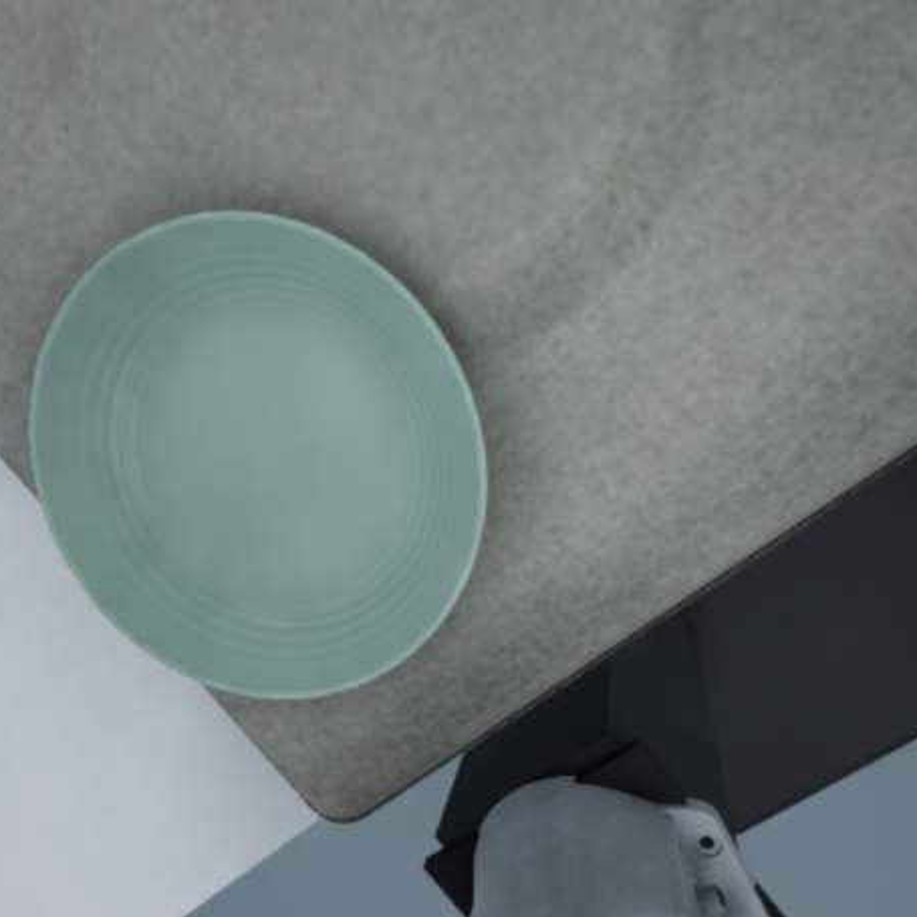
What is the width of the plate? Use cm. Round it.
roughly 19 cm
If I'm looking through this camera, how far away is the plate? Use cm. Round it.
The depth is 31 cm.
